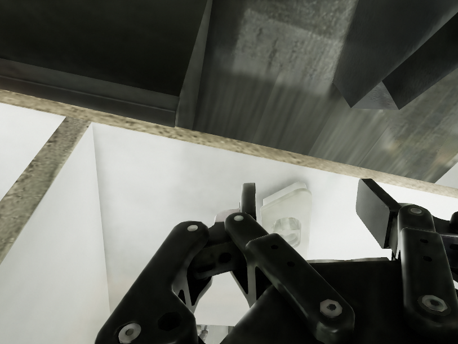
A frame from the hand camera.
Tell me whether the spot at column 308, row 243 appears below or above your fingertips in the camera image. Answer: Below.
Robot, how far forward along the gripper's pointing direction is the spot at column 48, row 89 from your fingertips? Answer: 15 millimeters.
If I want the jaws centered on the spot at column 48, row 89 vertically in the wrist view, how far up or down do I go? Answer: Up by 57 millimeters.
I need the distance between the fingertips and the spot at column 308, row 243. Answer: 75 millimeters.
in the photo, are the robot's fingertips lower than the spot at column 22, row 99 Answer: Yes.
